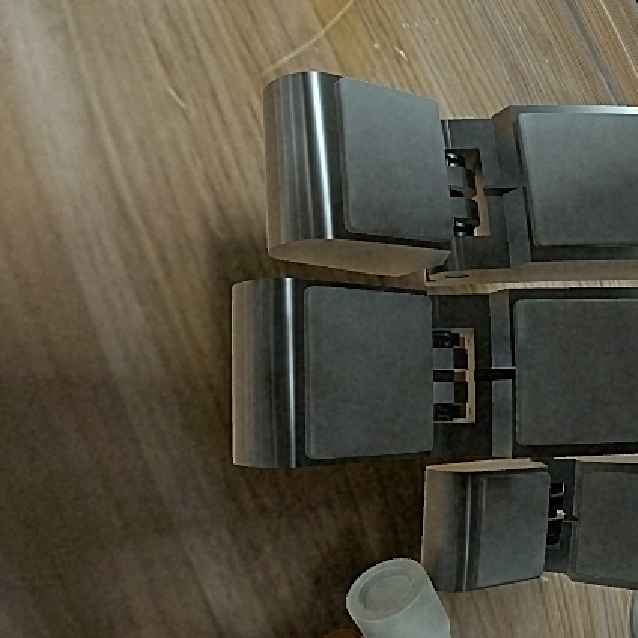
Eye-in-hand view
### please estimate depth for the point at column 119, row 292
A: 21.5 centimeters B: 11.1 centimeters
B: 11.1 centimeters

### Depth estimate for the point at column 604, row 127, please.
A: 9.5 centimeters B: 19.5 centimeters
A: 9.5 centimeters

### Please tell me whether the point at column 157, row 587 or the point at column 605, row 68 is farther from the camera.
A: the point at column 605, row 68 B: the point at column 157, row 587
A: the point at column 605, row 68

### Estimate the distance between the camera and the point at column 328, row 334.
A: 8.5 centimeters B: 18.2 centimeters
A: 8.5 centimeters

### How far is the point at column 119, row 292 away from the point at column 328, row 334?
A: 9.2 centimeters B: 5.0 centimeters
B: 5.0 centimeters

